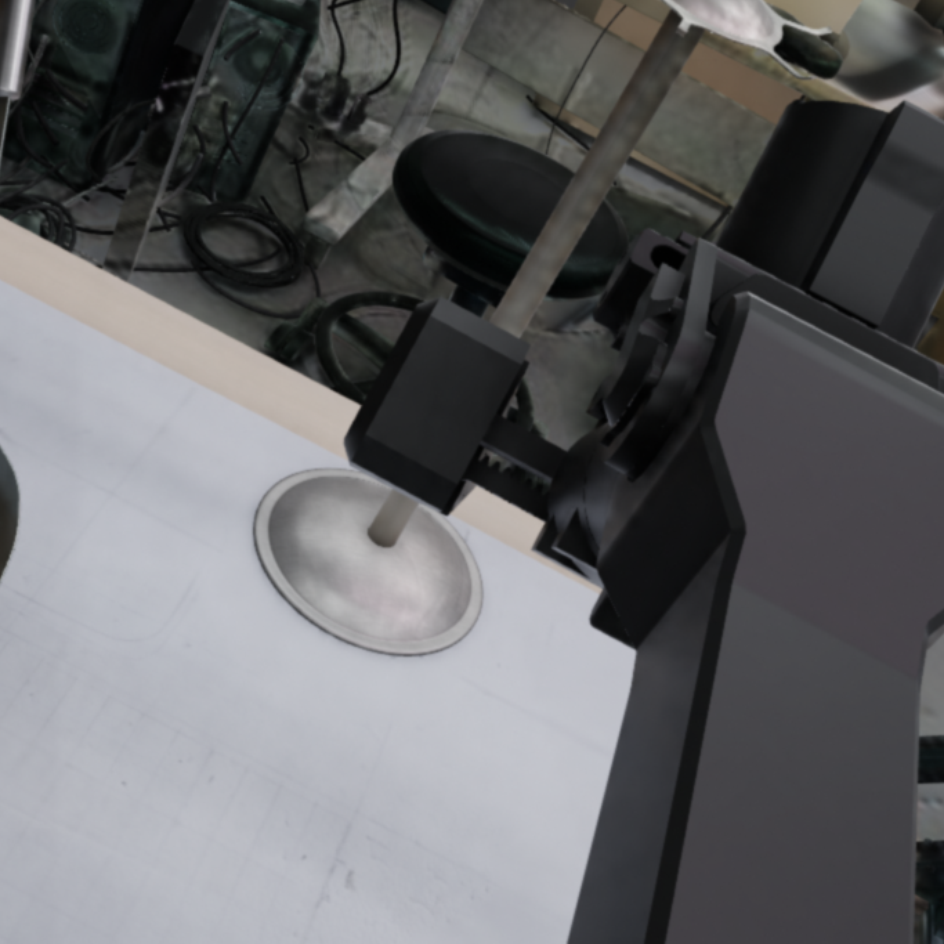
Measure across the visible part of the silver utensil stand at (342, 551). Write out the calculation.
Physical size ≈ 15.0 cm
Endpoints: (257, 507), (476, 621)
Apparent size = √((476 − 257)² + (621 − 507)²) = 247 px
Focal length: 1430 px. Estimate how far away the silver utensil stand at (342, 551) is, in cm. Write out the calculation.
Depth = focal length × physical size / apparent size = 1430 × 15.0 / 247 = 86.8 cm
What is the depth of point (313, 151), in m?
2.601
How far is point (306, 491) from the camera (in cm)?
88.7
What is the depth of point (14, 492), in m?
0.621
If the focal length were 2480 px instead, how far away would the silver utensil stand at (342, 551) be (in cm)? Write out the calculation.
Depth = focal length × physical size / apparent size = 2480 × 15.0 / 247 = 150.6 cm
